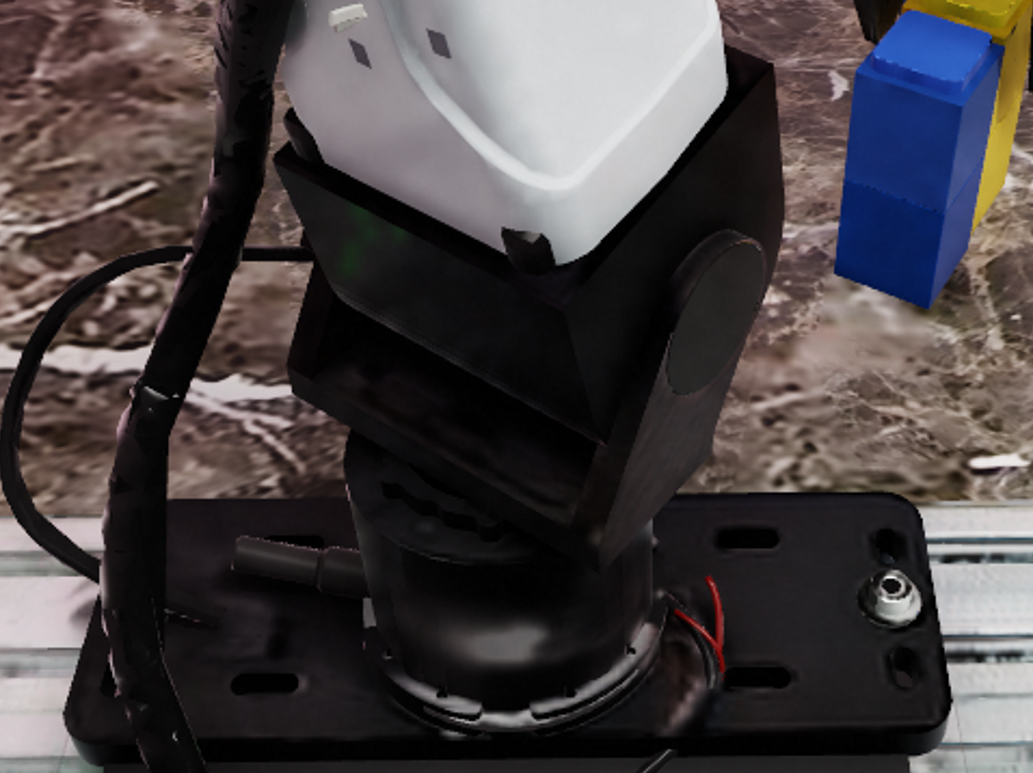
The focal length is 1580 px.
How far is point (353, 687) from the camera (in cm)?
36.2
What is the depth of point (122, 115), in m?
0.546
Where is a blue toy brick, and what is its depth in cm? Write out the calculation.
Position in the image: (917, 113)
Opposite edges: (892, 196), (950, 21)
Size in the image = √((950 - 892)² + (196 - 21)²) = 184 px
Physical size ≈ 5.2 cm
Depth = focal length × physical size / size in the image = 1580 × 5.2 / 184 = 44.7 cm
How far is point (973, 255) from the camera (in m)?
0.496
